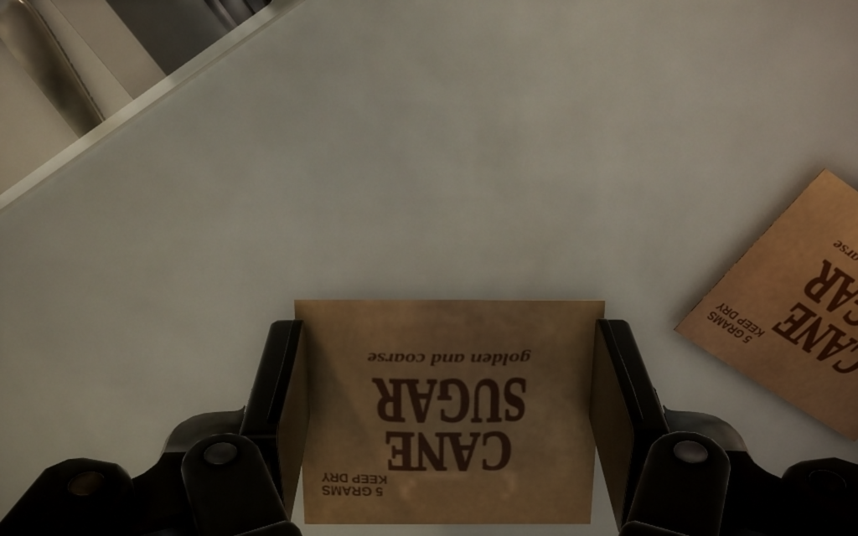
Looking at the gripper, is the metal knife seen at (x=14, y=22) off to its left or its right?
Left.
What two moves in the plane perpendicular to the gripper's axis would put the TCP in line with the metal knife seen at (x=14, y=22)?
Left 15.9 cm, up 2.5 cm.
